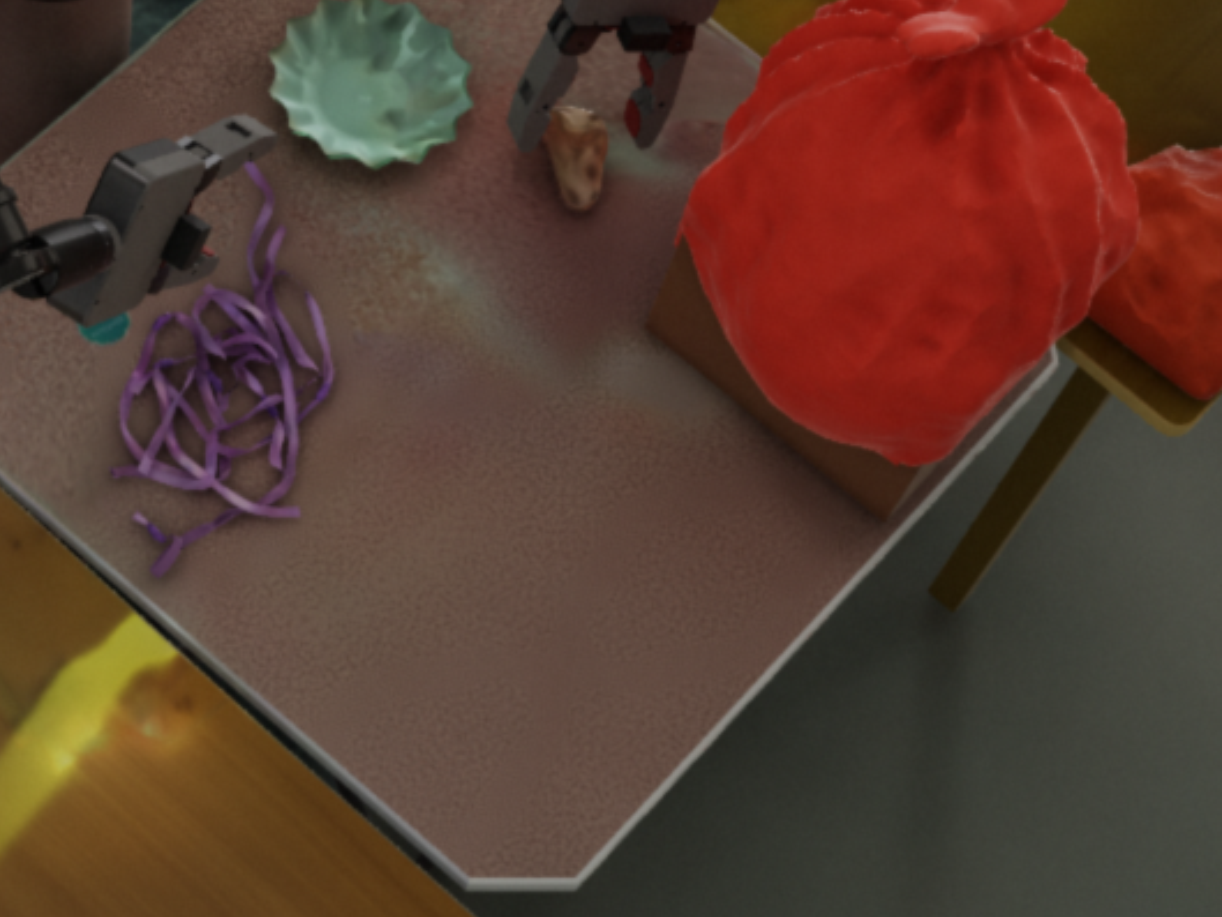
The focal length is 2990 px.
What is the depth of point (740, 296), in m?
2.571
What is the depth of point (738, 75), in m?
2.924
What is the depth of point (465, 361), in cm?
275.7
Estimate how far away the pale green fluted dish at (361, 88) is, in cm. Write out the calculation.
Physical size ≈ 18.6 cm
Opposite edges: (270, 85), (464, 73)
Apparent size = √((464 − 270)² + (85 − 73)²) = 194 px
Distance from the camera = focal length × physical size ÷ apparent size = 2990 × 18.6 ÷ 194 = 286.7 cm
